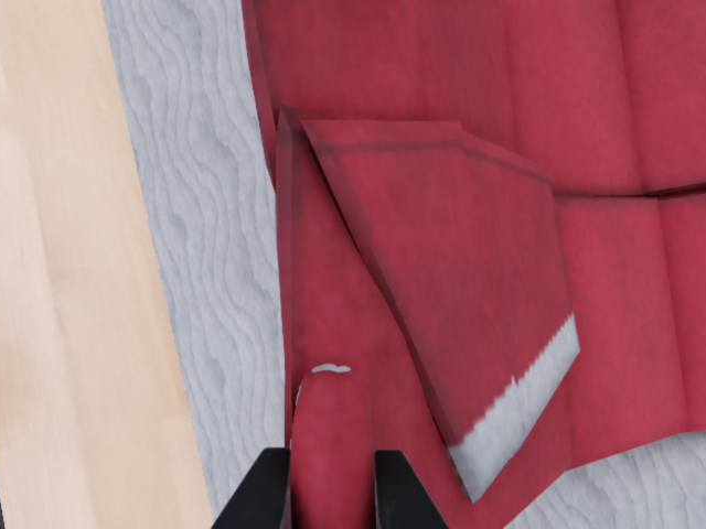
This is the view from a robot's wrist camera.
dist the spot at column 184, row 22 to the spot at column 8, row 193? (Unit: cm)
16.4

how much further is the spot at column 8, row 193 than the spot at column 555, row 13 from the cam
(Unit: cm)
15.4

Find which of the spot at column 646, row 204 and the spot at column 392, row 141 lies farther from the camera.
spot at column 646, row 204

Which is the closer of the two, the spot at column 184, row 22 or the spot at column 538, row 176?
spot at column 538, row 176

